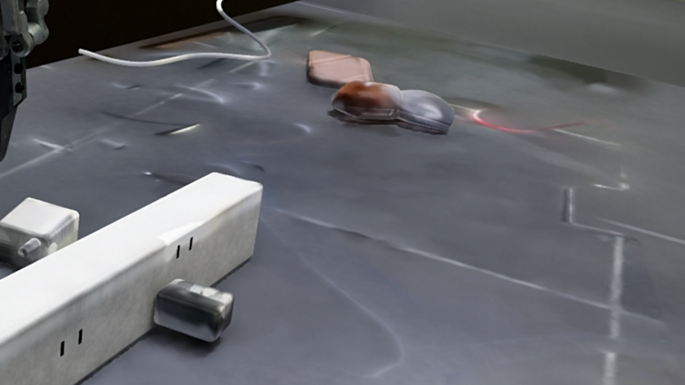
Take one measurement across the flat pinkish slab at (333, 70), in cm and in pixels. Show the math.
True span: about 7.2 cm
Endpoints: (307, 66), (372, 76)
Span in pixels = sqrt((372 - 307)^2 + (76 - 66)^2) = 66 px
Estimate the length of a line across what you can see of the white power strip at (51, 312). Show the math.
True span: about 5.9 cm
Endpoints: (28, 266), (85, 377)
Span in pixels = sqrt((85 - 28)^2 + (377 - 266)^2) = 125 px
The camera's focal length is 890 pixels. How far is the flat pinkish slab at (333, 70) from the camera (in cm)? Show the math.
Distance from the camera = focal length * true span / span in pixels = 890 * 7.2 / 66 = 97.1 cm
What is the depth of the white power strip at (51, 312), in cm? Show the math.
Distance from the camera = focal length * true span / span in pixels = 890 * 5.9 / 125 = 42.0 cm
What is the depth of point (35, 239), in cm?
49.2
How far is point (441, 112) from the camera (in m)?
0.850
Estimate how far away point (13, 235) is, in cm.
49.7
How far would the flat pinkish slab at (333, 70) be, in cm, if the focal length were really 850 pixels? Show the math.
Distance from the camera = focal length * true span / span in pixels = 850 * 7.2 / 66 = 92.7 cm
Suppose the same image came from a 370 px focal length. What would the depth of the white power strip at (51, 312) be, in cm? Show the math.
Distance from the camera = focal length * true span / span in pixels = 370 * 5.9 / 125 = 17.5 cm
